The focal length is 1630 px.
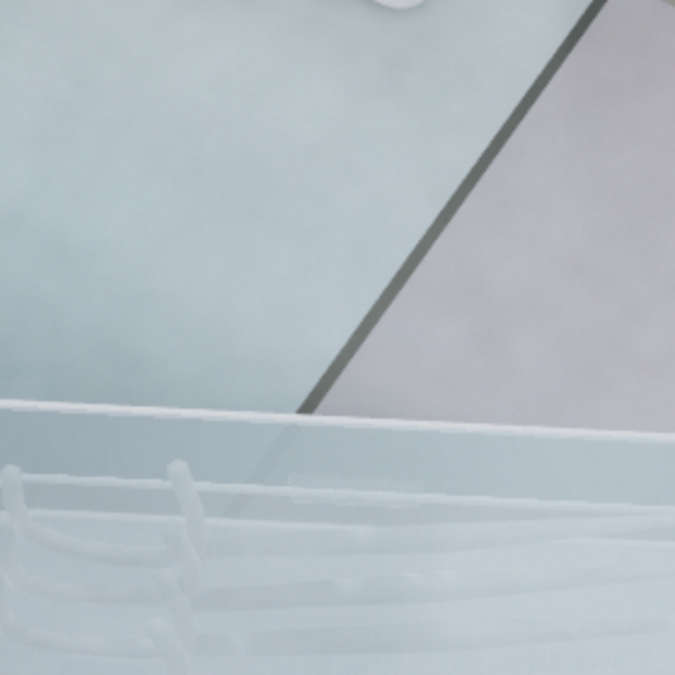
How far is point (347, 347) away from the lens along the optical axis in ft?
0.792

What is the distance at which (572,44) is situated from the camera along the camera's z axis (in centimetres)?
27.5

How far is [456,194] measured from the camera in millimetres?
257

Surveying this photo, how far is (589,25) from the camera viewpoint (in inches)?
10.91

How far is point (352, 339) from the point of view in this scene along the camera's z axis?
9.53 inches
